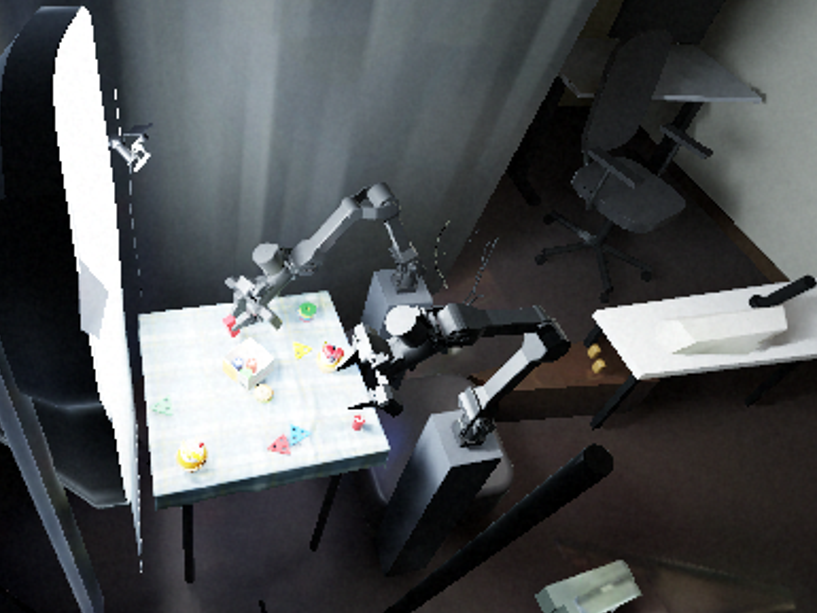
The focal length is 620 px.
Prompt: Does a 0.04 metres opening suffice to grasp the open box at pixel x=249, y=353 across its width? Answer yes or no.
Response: No.

